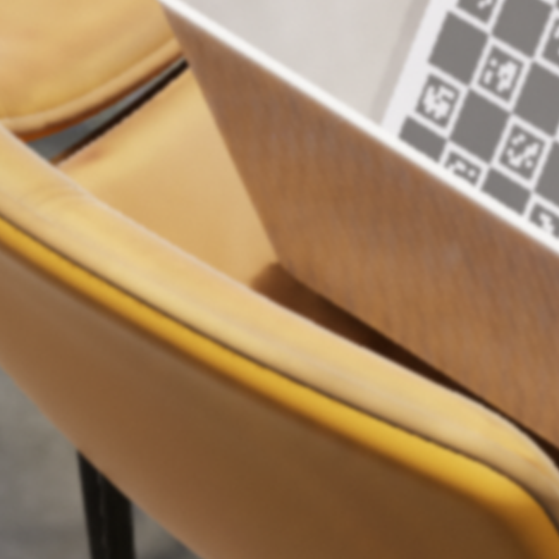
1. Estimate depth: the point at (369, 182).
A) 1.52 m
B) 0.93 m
A
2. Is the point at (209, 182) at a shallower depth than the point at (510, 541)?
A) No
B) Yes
A
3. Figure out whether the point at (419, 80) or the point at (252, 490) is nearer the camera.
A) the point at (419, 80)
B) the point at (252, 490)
B
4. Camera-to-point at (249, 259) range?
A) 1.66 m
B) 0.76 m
A
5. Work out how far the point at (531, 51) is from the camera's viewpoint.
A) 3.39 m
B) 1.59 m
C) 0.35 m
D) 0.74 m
B
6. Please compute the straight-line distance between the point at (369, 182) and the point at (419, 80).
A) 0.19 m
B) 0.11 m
B
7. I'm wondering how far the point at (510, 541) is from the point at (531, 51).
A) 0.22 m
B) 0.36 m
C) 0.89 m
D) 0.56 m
B
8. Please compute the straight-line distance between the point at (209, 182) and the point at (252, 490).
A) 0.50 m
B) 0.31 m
B
